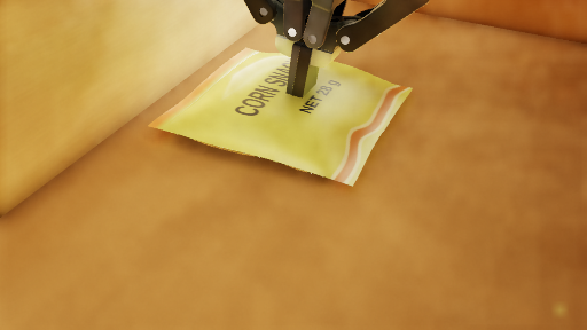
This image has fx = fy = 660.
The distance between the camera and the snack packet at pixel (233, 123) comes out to 36.1 cm.
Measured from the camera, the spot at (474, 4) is 52.8 cm away.
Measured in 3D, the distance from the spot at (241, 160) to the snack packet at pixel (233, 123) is 2.2 cm.
